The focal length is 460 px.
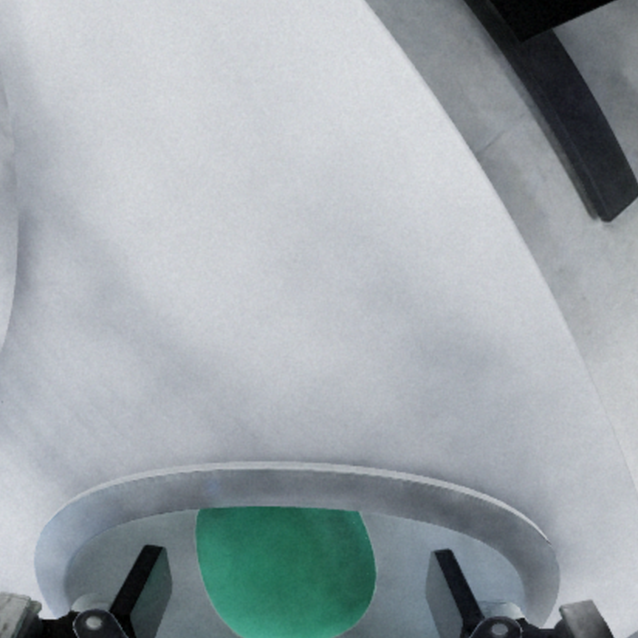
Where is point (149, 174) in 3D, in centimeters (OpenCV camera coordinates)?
(-2.9, -2.4, 7.2)

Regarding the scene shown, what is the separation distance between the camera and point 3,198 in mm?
68

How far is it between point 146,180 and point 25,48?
37 mm

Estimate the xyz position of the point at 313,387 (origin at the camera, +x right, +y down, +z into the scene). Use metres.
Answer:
(-0.001, 0.013, 0.086)

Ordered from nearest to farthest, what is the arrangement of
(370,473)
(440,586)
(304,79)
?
1. (304,79)
2. (370,473)
3. (440,586)

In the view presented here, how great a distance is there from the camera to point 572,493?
0.329 ft

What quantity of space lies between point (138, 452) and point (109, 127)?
0.221 ft

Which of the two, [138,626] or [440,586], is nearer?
[138,626]

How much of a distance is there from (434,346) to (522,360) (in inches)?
0.77

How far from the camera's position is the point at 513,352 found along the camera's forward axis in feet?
0.28

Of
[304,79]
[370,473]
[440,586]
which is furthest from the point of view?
[440,586]

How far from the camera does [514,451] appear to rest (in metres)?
0.09

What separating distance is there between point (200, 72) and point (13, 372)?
0.08m

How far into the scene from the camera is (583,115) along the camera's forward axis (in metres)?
0.44

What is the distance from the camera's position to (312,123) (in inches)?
2.72

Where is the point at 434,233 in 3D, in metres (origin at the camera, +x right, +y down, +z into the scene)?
(0.020, -0.014, 0.076)

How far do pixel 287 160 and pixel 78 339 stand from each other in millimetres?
55

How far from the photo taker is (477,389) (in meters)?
0.09

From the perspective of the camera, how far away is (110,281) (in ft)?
0.26

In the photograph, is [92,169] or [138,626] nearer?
[92,169]

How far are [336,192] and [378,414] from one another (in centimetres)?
4.4

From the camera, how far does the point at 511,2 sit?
36.1 centimetres

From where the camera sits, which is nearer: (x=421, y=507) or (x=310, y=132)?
(x=310, y=132)
